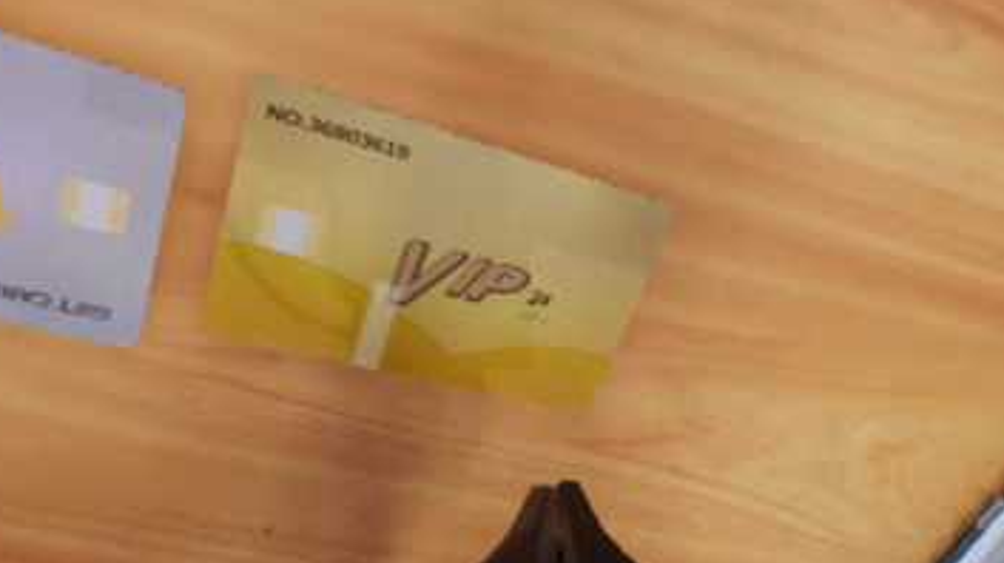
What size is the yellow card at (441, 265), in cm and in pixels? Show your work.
True size ≈ 8.6 cm
Edge pixels: (227, 200), (627, 323)
Apparent size = √((627 - 227)² + (323 - 200)²) = 418 px
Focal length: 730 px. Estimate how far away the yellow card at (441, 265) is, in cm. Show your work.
Distance from the camera = focal length × true size / apparent size = 730 × 8.6 / 418 = 15.0 cm
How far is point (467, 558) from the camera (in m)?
0.185
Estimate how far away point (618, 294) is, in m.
0.160
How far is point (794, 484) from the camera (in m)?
0.194
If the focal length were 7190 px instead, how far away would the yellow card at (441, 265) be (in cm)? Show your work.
Distance from the camera = focal length × true size / apparent size = 7190 × 8.6 / 418 = 147.9 cm
